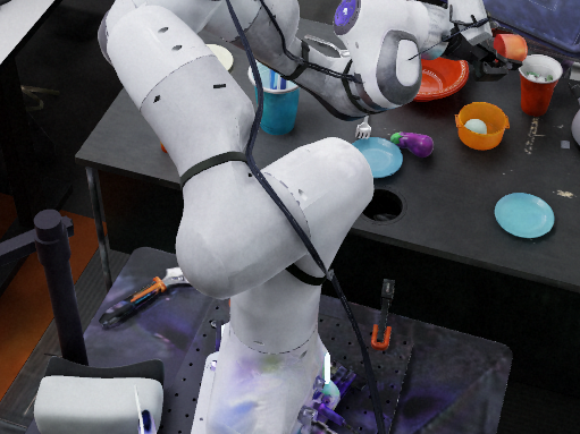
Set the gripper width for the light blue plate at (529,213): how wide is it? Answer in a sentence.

To fit around the light blue plate at (529,213), the fingers should spread 0.10m.

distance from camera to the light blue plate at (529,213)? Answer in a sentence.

The light blue plate at (529,213) lies at roughly 1.77m from the camera.

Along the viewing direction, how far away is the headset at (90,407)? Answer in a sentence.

From where the picture was taken, the headset at (90,407) is about 1.34m away.

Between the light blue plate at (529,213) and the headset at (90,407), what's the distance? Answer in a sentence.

Measured in 3D, the distance from the light blue plate at (529,213) to the headset at (90,407) is 0.78m.

